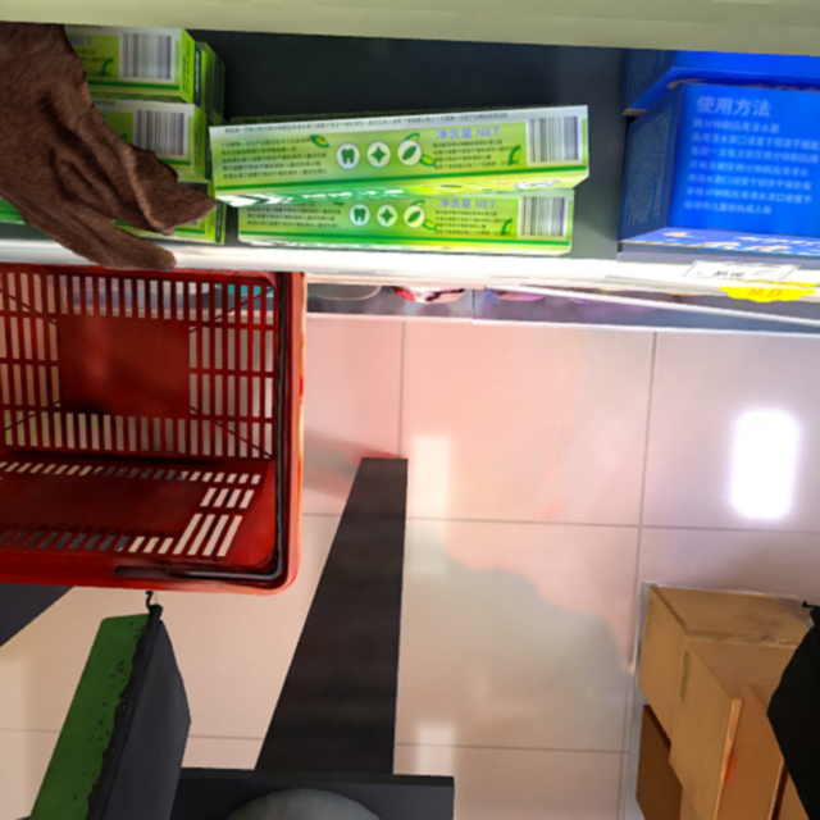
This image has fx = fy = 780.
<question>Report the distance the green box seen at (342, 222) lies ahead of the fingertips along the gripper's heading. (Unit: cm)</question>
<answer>About 33.5 cm along the axis.</answer>
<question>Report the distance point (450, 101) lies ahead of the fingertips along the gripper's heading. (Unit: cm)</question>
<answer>About 41.1 cm along the axis.</answer>
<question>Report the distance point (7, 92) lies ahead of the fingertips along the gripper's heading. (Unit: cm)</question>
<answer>About 30.0 cm along the axis.</answer>
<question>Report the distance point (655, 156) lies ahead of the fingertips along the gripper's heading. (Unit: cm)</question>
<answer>About 33.2 cm along the axis.</answer>
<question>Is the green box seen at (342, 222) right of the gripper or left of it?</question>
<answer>Left, no doubt.</answer>
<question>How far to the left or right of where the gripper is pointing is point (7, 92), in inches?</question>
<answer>7.8 in left, approximately.</answer>
